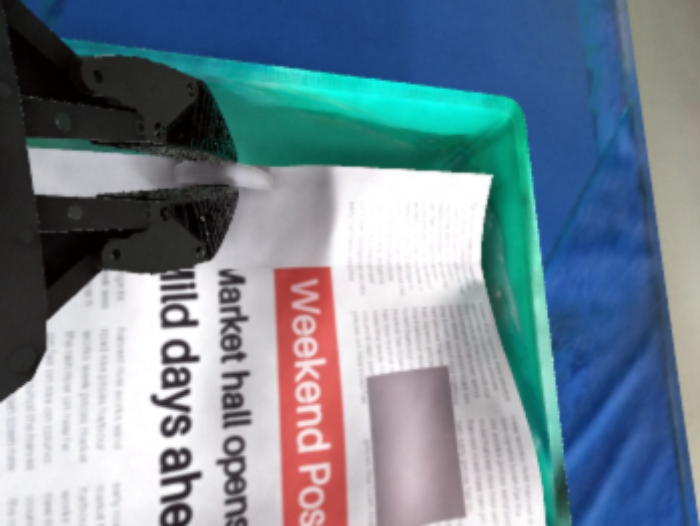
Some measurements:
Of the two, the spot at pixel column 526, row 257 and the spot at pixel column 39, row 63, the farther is the spot at pixel column 526, row 257.
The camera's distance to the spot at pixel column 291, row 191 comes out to 21 centimeters.
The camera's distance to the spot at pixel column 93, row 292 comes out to 19 centimeters.
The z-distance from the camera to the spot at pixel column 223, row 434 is 20 centimeters.
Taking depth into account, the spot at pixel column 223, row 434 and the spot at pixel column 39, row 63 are 17 centimeters apart.
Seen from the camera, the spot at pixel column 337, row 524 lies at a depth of 20 centimeters.
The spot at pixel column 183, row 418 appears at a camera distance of 19 centimeters.
